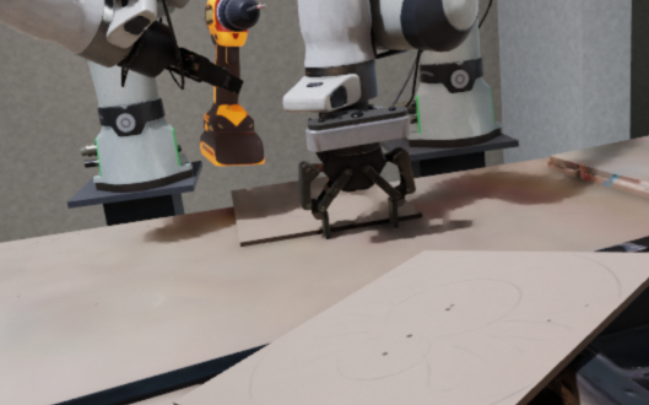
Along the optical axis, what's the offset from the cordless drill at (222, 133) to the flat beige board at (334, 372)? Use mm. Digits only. -447
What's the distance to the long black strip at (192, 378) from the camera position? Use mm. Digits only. 548
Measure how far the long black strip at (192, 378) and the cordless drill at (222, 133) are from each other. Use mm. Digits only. 455
